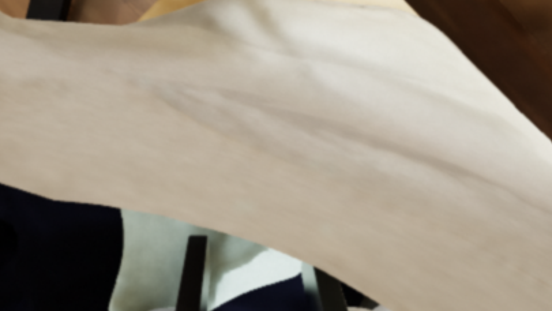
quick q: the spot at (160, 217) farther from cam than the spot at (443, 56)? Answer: no
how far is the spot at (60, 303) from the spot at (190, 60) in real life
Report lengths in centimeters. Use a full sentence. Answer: distance from the spot at (190, 60) to the spot at (60, 303) is roughly 13.4 centimeters
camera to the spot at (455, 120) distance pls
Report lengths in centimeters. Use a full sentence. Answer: The spot at (455, 120) appears at a camera distance of 21.4 centimeters.
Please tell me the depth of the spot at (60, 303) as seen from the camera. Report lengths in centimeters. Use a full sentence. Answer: The depth of the spot at (60, 303) is 14.8 centimeters.
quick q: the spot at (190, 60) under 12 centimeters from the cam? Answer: no
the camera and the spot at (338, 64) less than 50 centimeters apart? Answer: yes
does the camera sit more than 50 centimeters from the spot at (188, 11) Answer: no
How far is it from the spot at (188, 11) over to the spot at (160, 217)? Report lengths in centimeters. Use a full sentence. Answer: In the real scene, the spot at (188, 11) and the spot at (160, 217) are separated by 17.0 centimeters, point to point.
